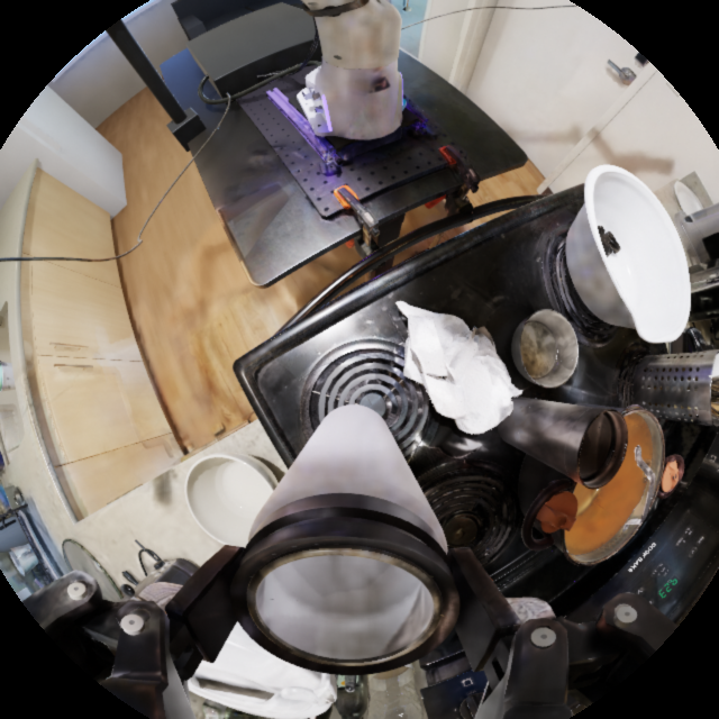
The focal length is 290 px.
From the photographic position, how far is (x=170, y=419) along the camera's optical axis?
1.29m

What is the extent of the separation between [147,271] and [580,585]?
84.06 inches

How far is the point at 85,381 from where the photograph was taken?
2.531 ft

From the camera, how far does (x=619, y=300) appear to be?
25.7 cm

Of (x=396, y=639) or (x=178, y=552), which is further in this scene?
(x=178, y=552)

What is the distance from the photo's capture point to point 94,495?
22.96 inches

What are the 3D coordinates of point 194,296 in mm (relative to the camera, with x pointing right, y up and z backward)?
(-864, 333, -1311)

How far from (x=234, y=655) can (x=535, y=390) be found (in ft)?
1.74

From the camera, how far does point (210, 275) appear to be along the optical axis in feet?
4.31

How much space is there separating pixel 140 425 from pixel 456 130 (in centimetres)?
150.6

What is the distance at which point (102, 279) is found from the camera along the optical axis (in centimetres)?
107.2

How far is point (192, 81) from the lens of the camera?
45.9 centimetres

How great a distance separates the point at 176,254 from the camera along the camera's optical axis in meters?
1.32

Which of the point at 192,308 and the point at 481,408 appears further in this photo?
the point at 192,308

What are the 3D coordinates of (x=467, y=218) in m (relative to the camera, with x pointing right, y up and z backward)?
(0.200, 0.260, -0.459)

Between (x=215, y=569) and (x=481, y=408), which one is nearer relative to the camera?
(x=215, y=569)

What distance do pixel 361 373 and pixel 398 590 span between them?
0.33m
